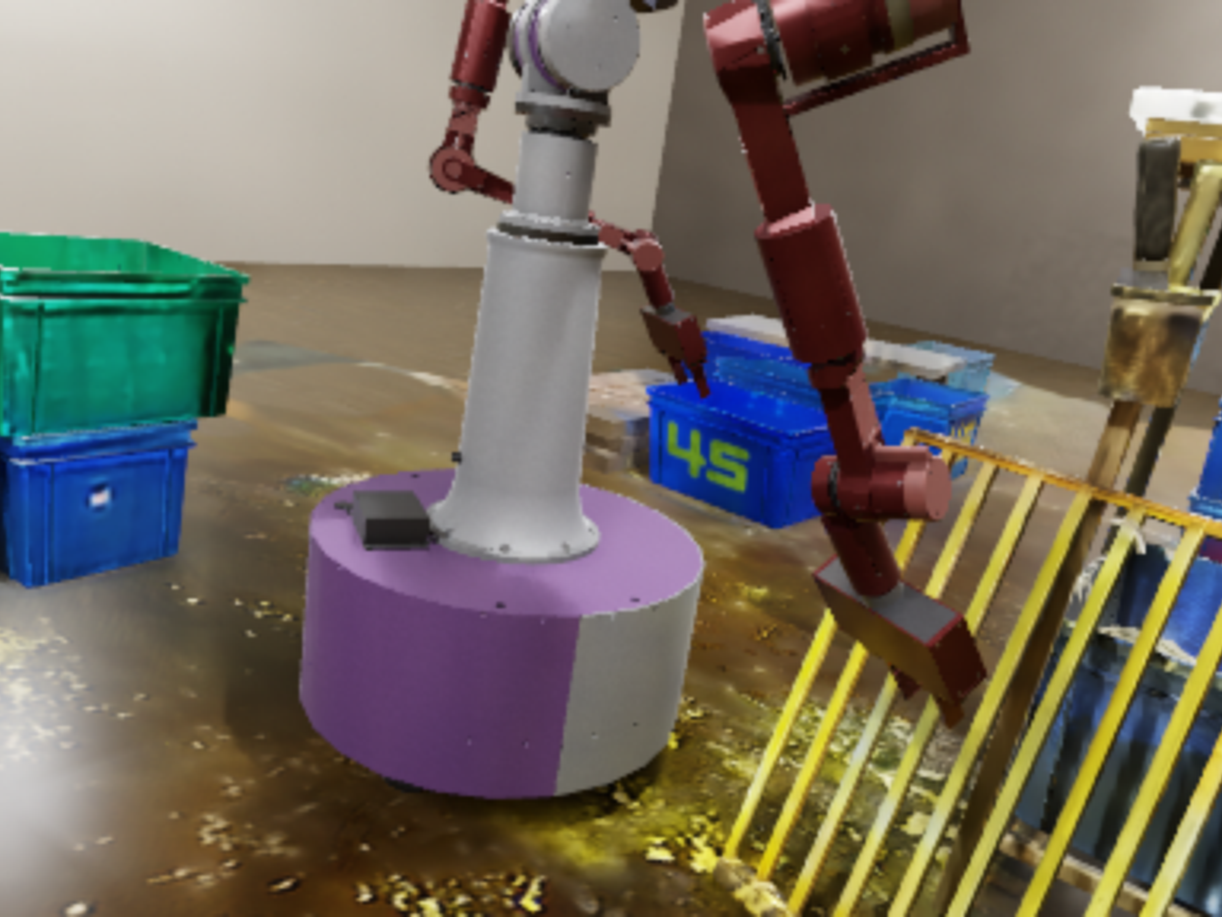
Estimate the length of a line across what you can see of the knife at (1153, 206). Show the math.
Physical span ≈ 14.0 cm
Endpoints: (1142, 286), (1164, 137)
Span in pixels = √((1164 − 1142)² + (286 − 137)²) = 151 px
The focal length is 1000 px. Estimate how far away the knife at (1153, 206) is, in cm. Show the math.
Depth = focal length × physical span ÷ span in pixels = 1000 × 14.0 ÷ 151 = 92.7 cm
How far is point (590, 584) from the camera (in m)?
1.289
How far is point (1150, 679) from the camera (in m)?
1.097
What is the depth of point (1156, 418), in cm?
146.0
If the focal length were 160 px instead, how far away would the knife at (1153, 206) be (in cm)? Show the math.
Depth = focal length × physical span ÷ span in pixels = 160 × 14.0 ÷ 151 = 14.8 cm
